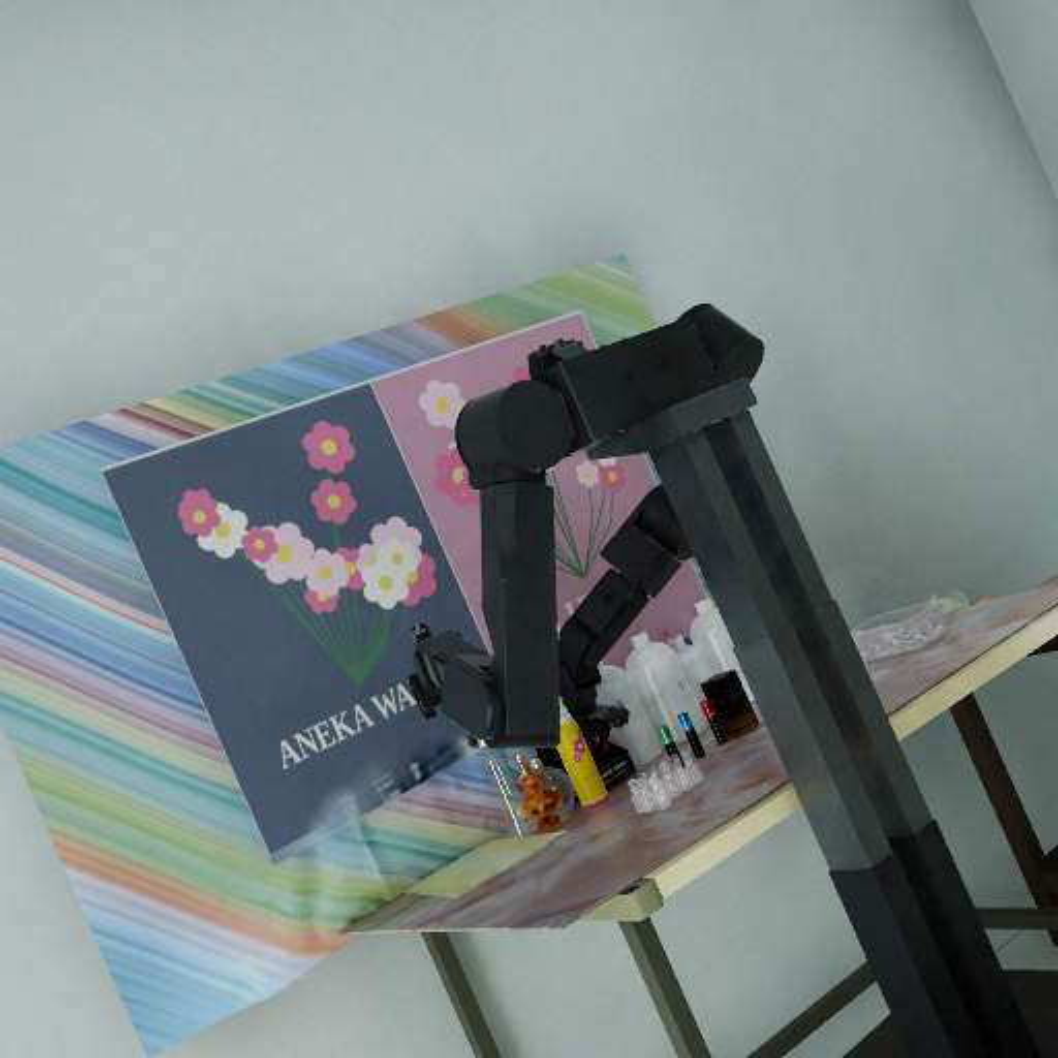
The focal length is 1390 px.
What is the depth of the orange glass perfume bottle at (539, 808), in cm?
229.3
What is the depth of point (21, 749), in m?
2.029
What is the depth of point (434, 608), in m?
2.424
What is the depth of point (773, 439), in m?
2.922
